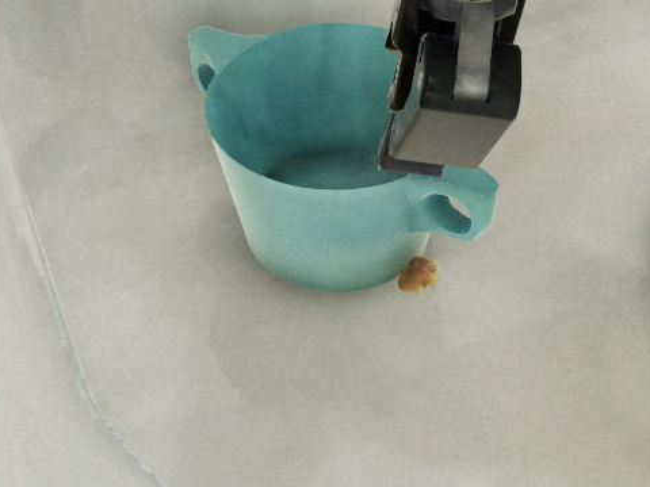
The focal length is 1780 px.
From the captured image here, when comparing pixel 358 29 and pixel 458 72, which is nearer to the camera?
pixel 458 72

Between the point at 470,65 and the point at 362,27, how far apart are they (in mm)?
207

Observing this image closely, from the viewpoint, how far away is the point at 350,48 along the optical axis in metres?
0.69

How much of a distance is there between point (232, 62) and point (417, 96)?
0.20 meters

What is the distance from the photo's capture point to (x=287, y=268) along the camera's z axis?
66.0cm

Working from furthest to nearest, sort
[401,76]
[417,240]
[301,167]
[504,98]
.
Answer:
[301,167] > [417,240] > [401,76] > [504,98]

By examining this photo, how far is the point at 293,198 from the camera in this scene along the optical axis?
61.9 centimetres

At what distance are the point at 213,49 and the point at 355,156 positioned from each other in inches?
3.02

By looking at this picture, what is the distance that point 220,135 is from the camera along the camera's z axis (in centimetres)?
66.2

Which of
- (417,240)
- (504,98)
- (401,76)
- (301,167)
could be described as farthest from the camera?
(301,167)

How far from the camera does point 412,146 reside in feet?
1.68

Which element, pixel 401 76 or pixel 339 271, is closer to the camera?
pixel 401 76

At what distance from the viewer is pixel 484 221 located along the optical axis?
621 millimetres

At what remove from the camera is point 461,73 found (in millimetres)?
475

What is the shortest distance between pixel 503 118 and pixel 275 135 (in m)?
0.23

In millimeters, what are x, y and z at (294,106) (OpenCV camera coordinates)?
(-12, -54, 696)

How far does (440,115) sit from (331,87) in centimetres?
21.8

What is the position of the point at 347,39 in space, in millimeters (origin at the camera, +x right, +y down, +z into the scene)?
(9, -78, 684)

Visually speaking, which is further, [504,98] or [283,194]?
[283,194]

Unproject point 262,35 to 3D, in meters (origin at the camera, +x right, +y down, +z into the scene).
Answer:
(-0.024, -0.079, 0.676)

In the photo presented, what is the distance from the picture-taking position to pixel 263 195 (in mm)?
627

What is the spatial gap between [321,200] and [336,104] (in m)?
0.09

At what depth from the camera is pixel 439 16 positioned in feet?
1.67
